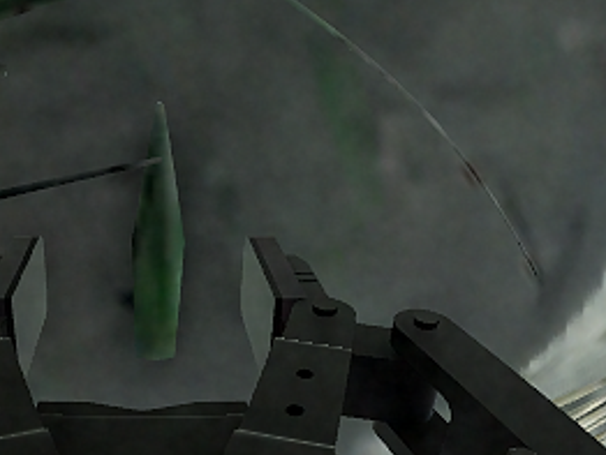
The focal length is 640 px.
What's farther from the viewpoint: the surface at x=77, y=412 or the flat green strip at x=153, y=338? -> The flat green strip at x=153, y=338.
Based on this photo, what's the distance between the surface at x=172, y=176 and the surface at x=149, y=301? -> Approx. 3.8 centimeters.
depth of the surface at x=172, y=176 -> Approx. 17.0 centimeters.
